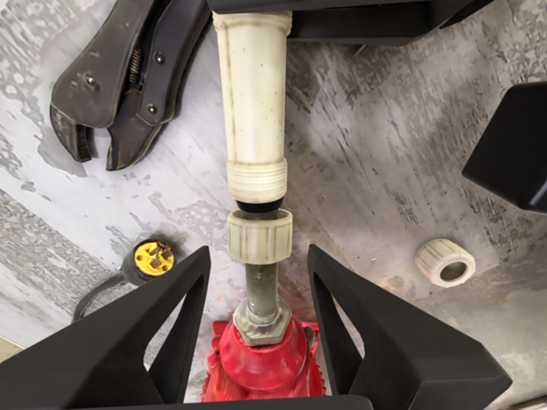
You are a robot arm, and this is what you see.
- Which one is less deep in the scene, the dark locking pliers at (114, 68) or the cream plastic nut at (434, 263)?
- The dark locking pliers.
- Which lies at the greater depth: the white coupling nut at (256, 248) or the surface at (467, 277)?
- The surface at (467, 277).
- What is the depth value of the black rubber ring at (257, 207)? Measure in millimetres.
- 104 mm.
